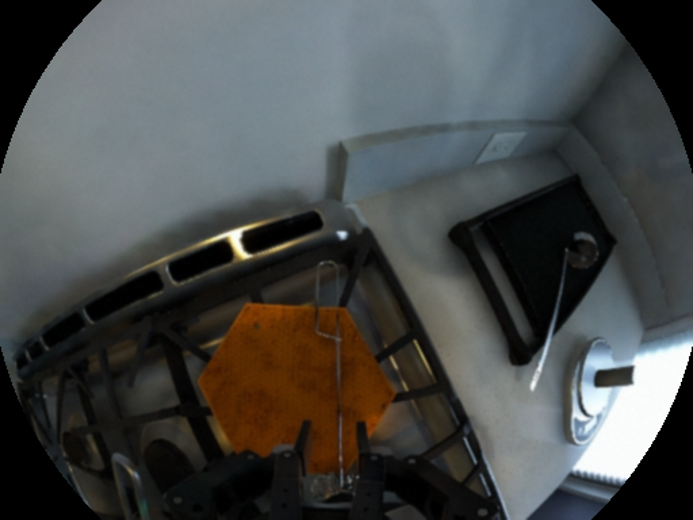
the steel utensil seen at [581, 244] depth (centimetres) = 29.9
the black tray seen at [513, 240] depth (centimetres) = 32.0
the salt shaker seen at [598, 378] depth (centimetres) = 21.3
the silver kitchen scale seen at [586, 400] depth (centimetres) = 21.1
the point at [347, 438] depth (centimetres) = 18.7
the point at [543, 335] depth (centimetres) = 26.2
